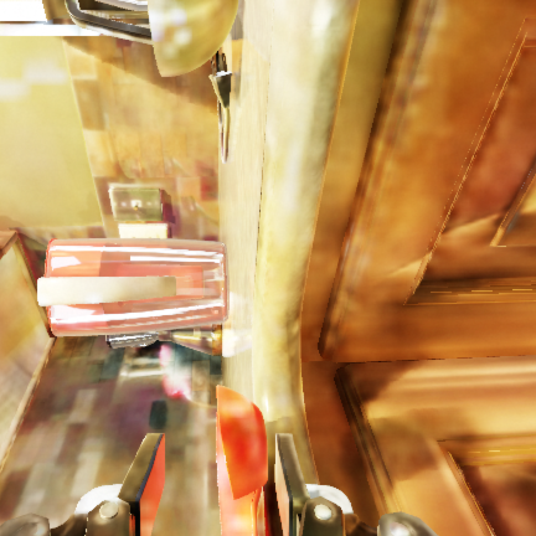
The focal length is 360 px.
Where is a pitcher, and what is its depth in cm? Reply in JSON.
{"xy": [170, 284], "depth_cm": 45.7}
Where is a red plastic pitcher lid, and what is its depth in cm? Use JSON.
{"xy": [235, 503], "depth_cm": 17.2}
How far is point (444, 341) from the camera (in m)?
0.27
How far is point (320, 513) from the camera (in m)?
0.10
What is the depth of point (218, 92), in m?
0.34
